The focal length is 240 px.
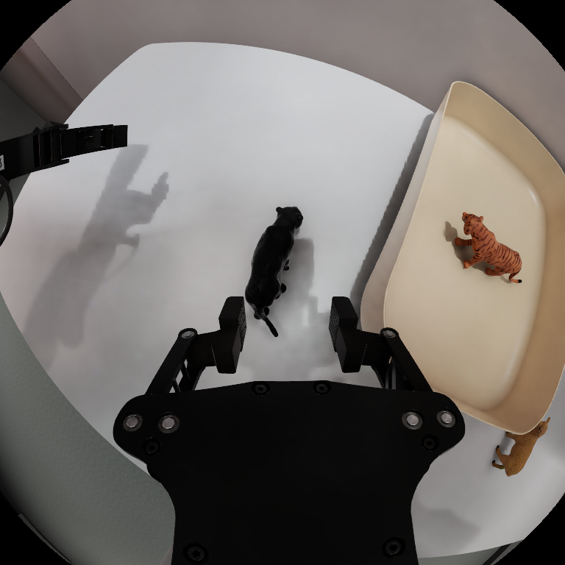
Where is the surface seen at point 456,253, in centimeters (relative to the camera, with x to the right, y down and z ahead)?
(18.6, -3.1, 21.2)

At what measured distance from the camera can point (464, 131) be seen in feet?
0.749

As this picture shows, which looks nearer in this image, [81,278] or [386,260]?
[386,260]

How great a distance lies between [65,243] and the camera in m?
0.232

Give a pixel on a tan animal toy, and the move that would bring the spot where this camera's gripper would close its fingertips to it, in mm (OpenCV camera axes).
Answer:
(510, 436), offset (294, 184, 57)

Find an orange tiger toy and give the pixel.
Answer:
(482, 251)

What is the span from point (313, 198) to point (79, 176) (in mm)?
338

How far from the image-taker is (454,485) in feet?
0.578

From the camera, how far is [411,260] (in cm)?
21.3

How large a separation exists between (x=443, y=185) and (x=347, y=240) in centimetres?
14.5

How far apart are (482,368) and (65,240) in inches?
21.31

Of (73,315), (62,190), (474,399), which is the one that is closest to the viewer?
(474,399)

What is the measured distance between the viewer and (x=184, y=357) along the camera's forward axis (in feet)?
0.245

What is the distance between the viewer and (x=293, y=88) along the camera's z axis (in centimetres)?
25.0

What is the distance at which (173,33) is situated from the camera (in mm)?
270

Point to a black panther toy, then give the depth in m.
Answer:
(263, 271), 0.163 m

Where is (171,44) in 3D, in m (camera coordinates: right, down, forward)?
(-0.229, -0.488, 0.288)

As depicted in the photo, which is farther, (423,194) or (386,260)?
(423,194)

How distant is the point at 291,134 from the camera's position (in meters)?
0.238

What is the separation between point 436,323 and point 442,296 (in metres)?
0.027
